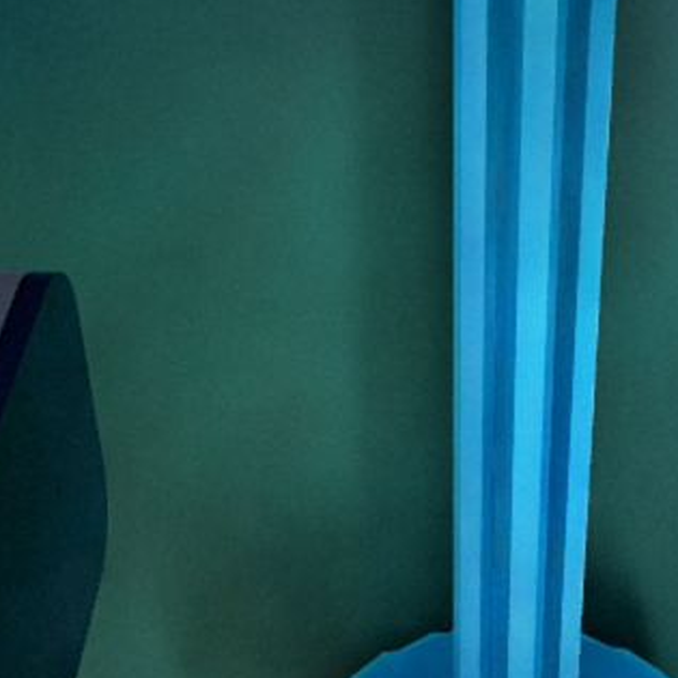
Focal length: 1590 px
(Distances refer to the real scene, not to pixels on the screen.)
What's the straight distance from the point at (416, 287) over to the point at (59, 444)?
around 60 millimeters
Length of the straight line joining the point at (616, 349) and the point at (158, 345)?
around 42 millimeters
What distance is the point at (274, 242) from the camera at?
around 141 millimeters
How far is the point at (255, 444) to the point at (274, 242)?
around 24 millimeters
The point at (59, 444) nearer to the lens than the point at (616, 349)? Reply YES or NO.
YES
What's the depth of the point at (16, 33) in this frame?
around 130 millimeters
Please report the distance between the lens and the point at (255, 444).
around 155 millimeters
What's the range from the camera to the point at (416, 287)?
around 143 millimeters
